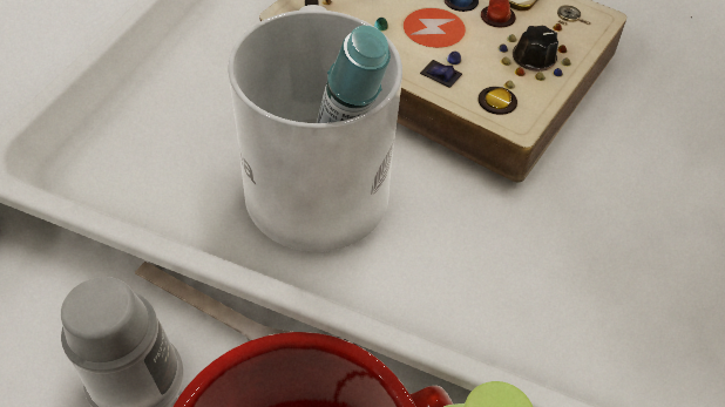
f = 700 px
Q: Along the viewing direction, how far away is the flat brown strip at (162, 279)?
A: 366 millimeters
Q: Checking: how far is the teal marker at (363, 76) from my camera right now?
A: 285 millimeters
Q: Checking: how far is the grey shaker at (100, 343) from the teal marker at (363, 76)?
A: 147 millimeters
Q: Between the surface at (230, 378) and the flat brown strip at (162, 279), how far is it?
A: 121 millimeters
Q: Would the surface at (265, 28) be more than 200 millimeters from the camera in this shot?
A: yes
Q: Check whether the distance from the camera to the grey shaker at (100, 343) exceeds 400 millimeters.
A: no
